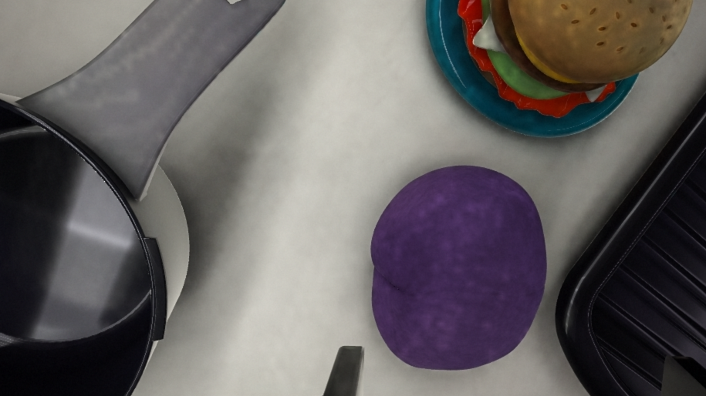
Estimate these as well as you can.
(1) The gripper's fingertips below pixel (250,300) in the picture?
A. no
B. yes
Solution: B
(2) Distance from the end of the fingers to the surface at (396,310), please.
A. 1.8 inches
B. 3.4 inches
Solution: A
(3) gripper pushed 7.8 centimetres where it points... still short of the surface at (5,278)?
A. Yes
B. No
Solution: B
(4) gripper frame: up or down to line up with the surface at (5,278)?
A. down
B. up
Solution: B
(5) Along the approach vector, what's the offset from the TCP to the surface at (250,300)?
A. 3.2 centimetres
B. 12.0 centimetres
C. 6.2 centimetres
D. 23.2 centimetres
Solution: C
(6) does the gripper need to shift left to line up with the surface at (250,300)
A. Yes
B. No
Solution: A
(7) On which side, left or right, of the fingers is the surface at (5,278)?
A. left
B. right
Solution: A
